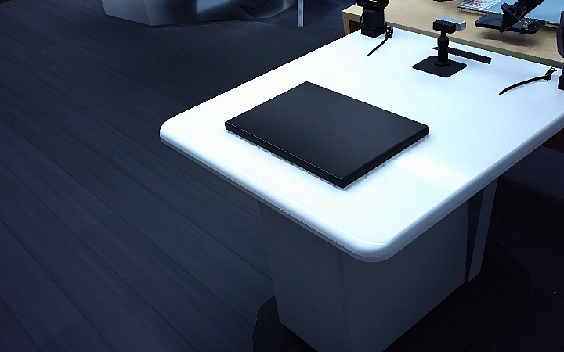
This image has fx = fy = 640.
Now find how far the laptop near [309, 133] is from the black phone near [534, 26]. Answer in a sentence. The distance of the black phone near [534, 26] from the laptop near [309, 133] is about 0.70 m.
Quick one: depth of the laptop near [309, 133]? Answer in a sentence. Looking through the camera, the laptop near [309, 133] is about 1.36 m away.
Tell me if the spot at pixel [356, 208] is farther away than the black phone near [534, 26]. nope
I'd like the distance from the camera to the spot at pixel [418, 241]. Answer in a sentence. The distance from the camera to the spot at pixel [418, 241] is 1.56 m.
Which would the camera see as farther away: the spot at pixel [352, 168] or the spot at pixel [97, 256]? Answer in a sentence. Of the spot at pixel [352, 168] and the spot at pixel [97, 256], the more remote from the camera is the spot at pixel [97, 256].
